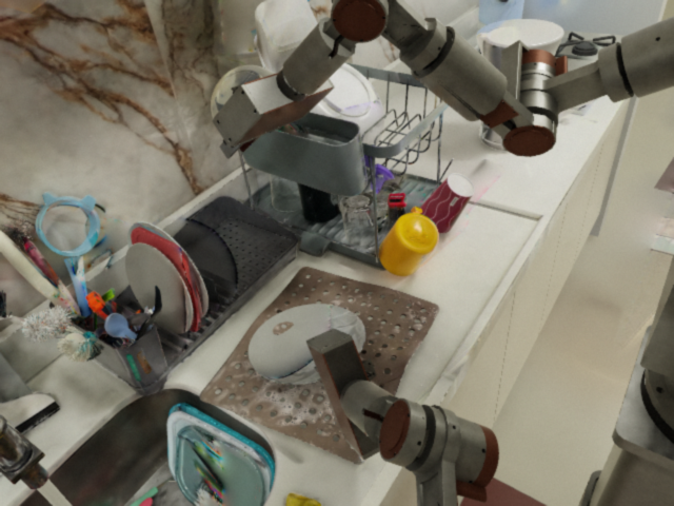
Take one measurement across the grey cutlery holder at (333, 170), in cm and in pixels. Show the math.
Physical size ≈ 13.1 cm
Edge pixels: (300, 183), (319, 114)
Size in the image = √((319 - 300)² + (183 - 114)²) = 72 px
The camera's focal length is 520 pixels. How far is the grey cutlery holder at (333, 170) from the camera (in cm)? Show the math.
Depth = focal length · physical size / size in the image = 520 · 13.1 / 72 = 94.6 cm
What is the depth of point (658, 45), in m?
0.624
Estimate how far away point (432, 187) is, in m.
1.225
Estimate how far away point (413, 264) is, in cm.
97.7
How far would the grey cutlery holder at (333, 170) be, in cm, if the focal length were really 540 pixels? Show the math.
Depth = focal length · physical size / size in the image = 540 · 13.1 / 72 = 98.2 cm
